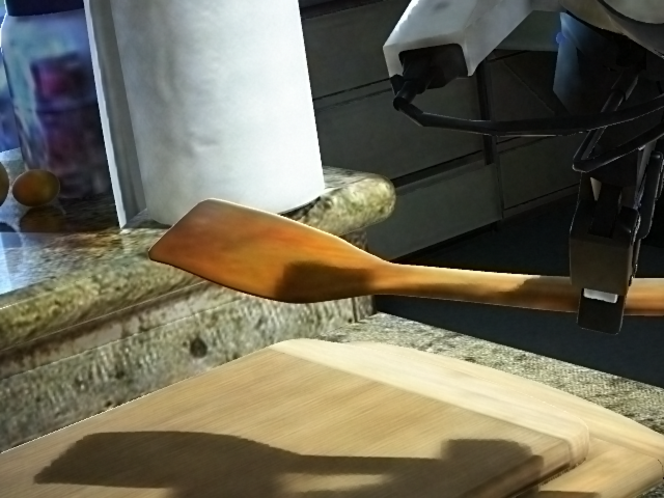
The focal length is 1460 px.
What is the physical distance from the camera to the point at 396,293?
30.45 inches

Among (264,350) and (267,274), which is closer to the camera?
(267,274)

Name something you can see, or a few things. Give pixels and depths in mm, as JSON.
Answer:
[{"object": "wooden spatula", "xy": [273, 258], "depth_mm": 800}, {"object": "fruit", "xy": [47, 187], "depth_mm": 1173}]

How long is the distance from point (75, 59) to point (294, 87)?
8.57 inches

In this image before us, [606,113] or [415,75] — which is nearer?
[606,113]

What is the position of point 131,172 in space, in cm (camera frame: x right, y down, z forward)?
(-15.1, -5.7, 109.7)

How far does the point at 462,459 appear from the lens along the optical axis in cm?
81.4

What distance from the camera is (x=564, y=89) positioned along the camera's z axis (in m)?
0.661

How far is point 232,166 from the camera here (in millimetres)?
1035

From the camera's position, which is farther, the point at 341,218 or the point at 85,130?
the point at 85,130

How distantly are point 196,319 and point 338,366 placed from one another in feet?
0.463

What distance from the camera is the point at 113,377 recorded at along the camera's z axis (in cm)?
103.3

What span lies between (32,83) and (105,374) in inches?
11.18

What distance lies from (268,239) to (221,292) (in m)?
0.271

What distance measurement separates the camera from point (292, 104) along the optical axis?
1.050 meters

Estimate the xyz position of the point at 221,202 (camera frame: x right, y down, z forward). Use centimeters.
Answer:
(-6.4, -2.7, 83.8)

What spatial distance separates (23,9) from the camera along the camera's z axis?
117.4 cm

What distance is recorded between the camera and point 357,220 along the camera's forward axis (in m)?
1.116
